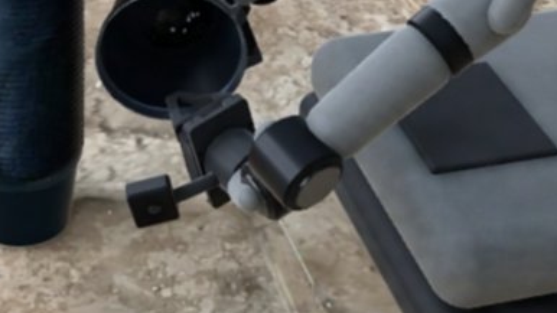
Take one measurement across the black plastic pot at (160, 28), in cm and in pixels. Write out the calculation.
Actual size ≈ 14.6 cm
Opposite edges: (96, 68), (232, 12)
Size in the image = √((232 − 96)² + (68 − 12)²) = 147 px
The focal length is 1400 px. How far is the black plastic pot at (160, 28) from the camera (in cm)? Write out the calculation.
Depth = focal length × actual size ÷ size in the image = 1400 × 14.6 ÷ 147 = 139.0 cm
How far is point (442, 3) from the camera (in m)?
1.18
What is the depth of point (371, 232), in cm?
156.4
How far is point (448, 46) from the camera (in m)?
1.17
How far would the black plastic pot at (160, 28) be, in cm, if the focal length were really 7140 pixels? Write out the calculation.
Depth = focal length × actual size ÷ size in the image = 7140 × 14.6 ÷ 147 = 709.1 cm
